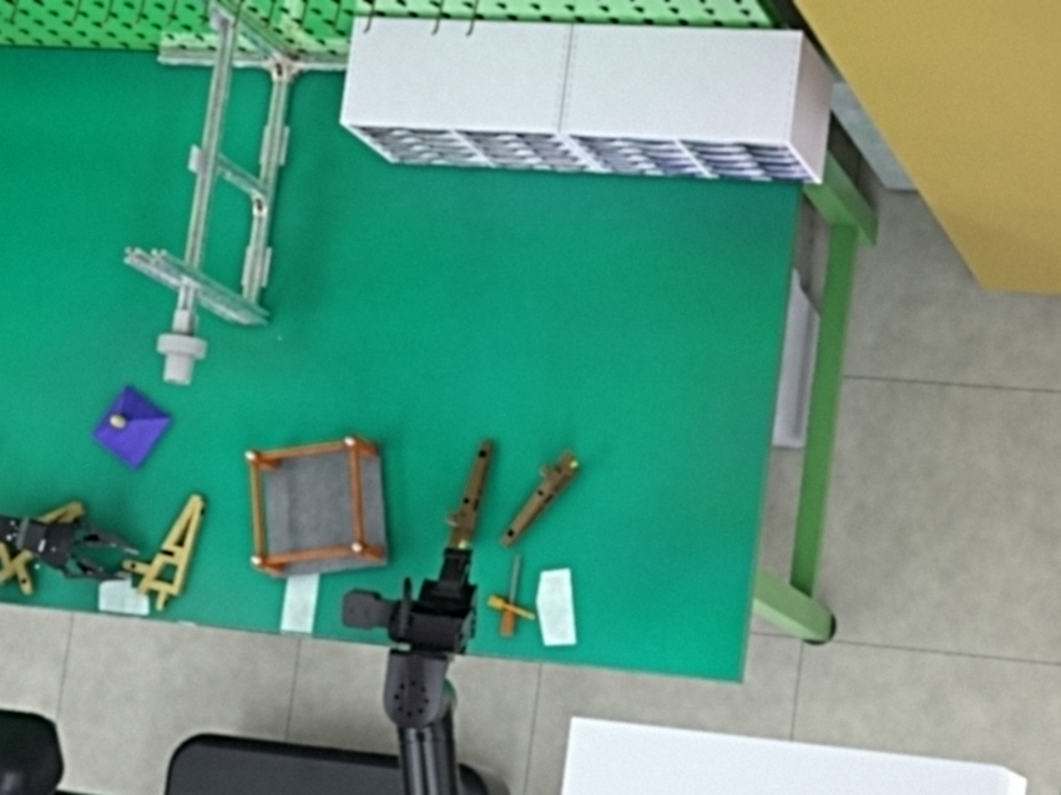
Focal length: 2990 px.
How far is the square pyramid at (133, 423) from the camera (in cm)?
455.6
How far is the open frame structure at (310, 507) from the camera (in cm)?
440.5
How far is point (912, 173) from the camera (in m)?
4.264
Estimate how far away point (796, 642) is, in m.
5.009
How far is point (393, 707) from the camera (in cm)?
379.0
